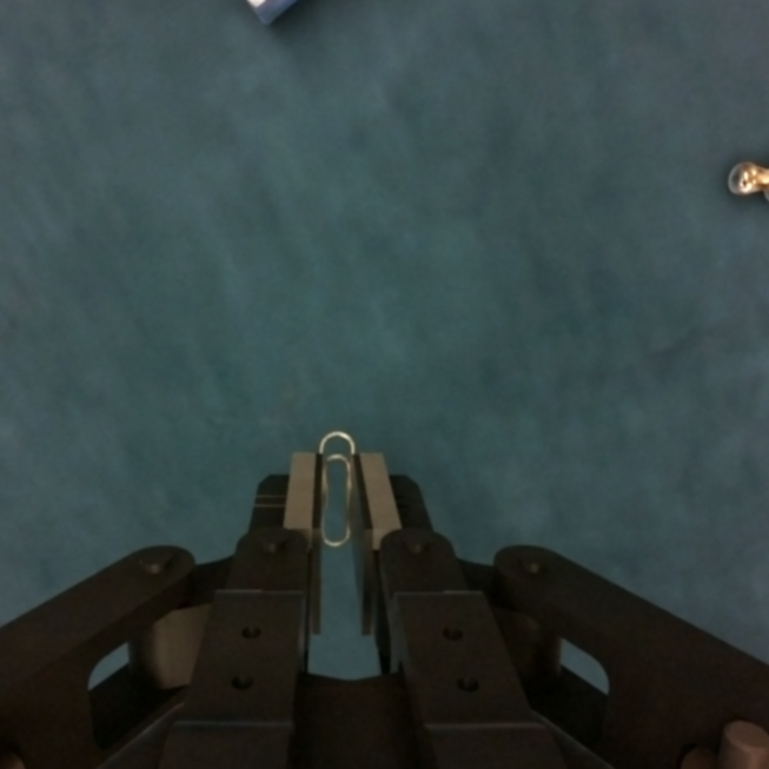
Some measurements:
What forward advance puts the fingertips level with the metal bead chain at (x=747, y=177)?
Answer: 5 cm.
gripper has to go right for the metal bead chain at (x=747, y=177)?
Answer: Yes.
